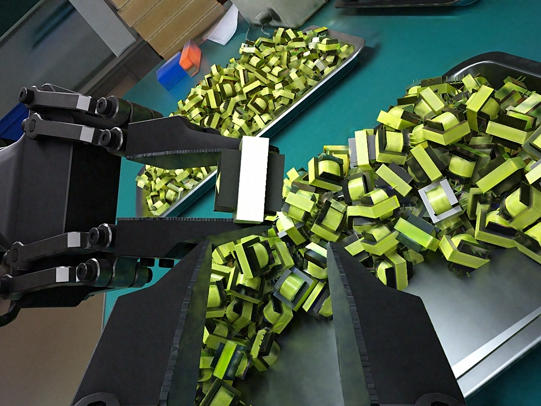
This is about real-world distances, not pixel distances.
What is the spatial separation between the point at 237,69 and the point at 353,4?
0.214 m

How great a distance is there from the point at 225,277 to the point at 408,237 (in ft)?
0.439

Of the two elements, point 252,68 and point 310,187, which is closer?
point 310,187

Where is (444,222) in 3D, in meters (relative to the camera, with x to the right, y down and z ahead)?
(0.108, 0.012, 0.345)

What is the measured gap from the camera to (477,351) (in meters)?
0.281

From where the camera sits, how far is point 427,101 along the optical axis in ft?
1.229

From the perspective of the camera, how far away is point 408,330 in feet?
0.293

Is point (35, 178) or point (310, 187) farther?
point (310, 187)

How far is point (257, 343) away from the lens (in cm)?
38.0

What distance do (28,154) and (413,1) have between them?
1.846ft

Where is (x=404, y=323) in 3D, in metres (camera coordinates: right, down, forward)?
(0.022, 0.020, 0.091)

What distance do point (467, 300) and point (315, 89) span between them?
1.366 ft

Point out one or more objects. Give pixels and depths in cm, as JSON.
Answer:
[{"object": "loose component", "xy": [373, 203], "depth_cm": 34.5}, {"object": "steel tray", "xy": [313, 92], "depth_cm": 69.1}]

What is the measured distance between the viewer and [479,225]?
319 mm

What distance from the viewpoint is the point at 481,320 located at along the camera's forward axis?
29.4 centimetres

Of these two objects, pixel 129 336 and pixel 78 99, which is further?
pixel 78 99

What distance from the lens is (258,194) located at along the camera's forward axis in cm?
15.8

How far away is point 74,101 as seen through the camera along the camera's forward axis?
0.207 m
